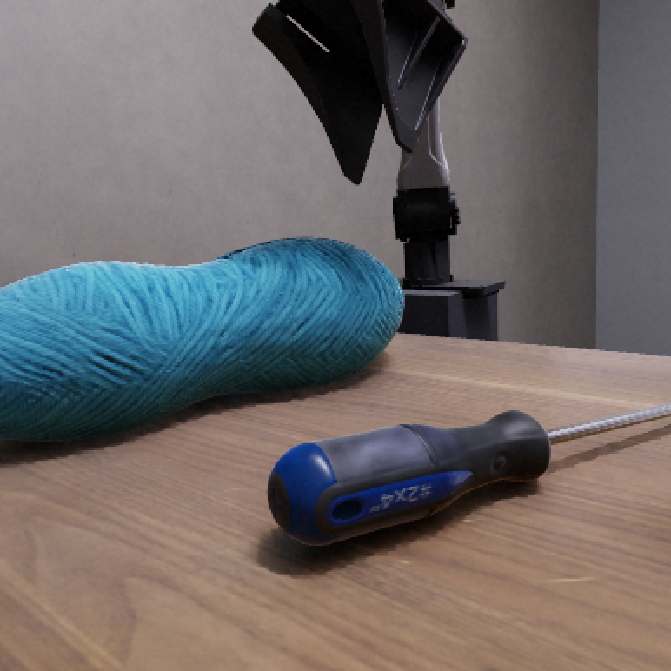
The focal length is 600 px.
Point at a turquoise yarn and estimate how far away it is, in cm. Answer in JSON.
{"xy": [160, 346], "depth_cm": 32.0}
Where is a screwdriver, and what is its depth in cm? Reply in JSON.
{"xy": [350, 501], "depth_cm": 19.8}
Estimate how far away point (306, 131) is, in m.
1.37
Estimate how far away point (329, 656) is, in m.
0.15
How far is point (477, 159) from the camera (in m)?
1.94
